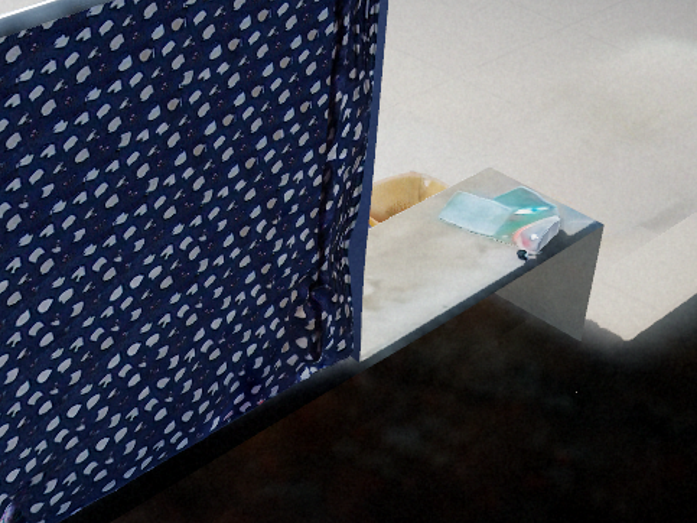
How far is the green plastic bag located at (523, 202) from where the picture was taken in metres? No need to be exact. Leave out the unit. 5.0
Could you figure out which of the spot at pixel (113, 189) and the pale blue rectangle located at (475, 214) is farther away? pale blue rectangle located at (475, 214)
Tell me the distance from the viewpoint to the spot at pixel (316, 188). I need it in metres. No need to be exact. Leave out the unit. 3.8
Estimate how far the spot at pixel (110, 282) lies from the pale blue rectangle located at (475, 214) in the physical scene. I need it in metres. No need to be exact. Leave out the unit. 1.8
